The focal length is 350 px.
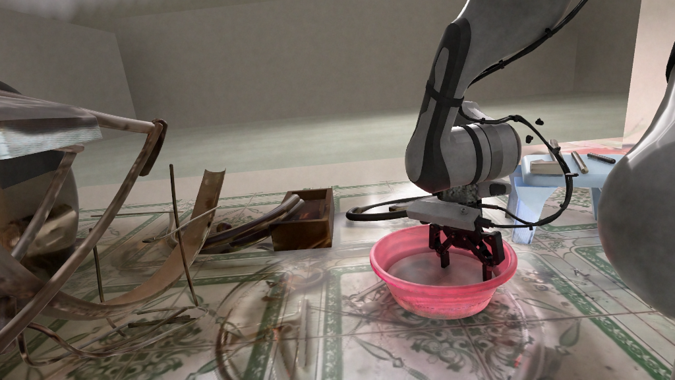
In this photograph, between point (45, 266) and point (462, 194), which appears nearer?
point (462, 194)

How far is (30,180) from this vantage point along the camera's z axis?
0.822 metres

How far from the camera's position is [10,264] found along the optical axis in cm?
33.6

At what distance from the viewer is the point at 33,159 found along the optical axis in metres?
0.845

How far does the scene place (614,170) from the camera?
19.6cm

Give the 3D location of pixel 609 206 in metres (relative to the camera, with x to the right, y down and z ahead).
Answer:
(0.145, 0.009, 0.188)

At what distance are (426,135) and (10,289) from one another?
0.514 m

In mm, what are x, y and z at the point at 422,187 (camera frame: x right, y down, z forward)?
(135, -4, 559)

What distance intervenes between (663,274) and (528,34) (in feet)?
1.127

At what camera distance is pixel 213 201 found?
2.777ft

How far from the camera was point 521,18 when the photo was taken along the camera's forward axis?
398mm

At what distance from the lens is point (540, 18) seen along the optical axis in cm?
40.0

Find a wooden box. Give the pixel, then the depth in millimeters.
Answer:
(312,216), 1072 millimeters

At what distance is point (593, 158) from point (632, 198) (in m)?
0.909

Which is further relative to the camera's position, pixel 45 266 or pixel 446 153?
pixel 45 266

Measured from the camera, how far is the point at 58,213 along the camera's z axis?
35.31 inches

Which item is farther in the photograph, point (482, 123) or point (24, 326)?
point (482, 123)

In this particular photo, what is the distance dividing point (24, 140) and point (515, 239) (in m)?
0.948
